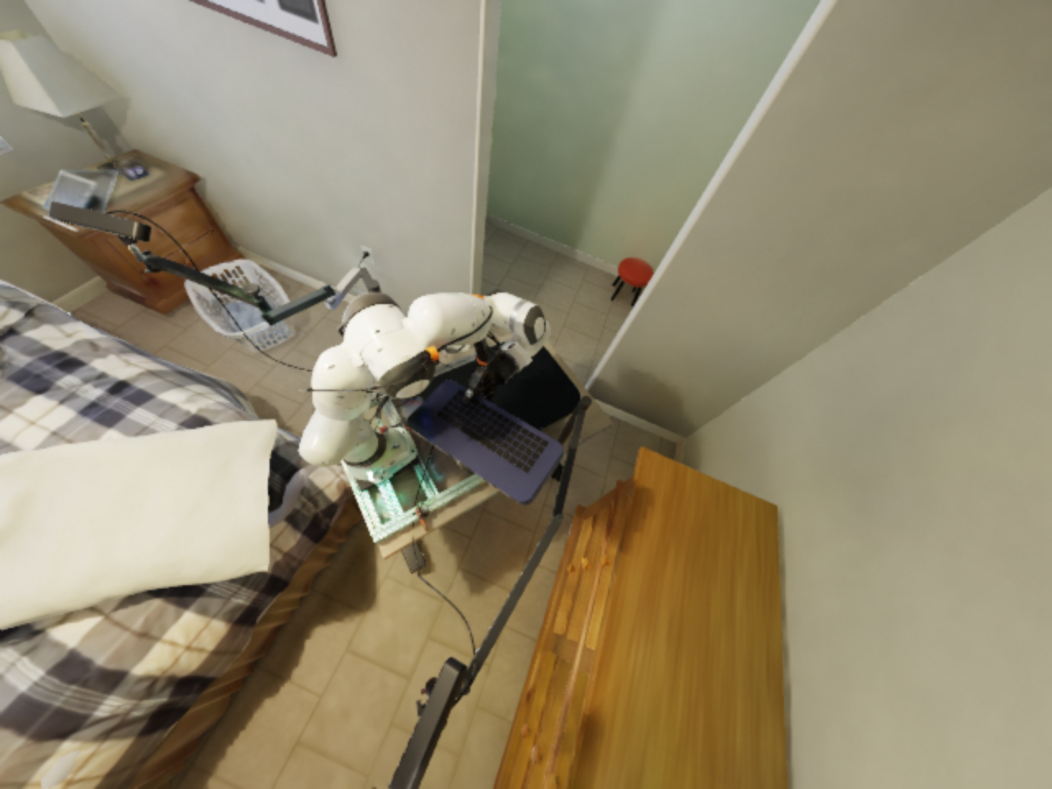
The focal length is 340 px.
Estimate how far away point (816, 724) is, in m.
0.863
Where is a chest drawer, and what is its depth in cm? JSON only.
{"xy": [592, 561], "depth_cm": 135.7}
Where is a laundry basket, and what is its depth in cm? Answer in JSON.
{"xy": [217, 329], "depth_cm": 187.4}
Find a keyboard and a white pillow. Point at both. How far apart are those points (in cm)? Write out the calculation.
Keyboard: pixel (492, 452), depth ≈ 79.7 cm
White pillow: pixel (178, 493), depth ≈ 98.0 cm
Offset across the image ≈ 94.2 cm
Depth offset = 98.0 − 79.7 = 18.3 cm
Distance = √(offset across the image² + depth offset²) = √(94.2² + 18.3²) = 96.0 cm
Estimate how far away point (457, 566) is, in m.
1.716
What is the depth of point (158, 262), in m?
0.775
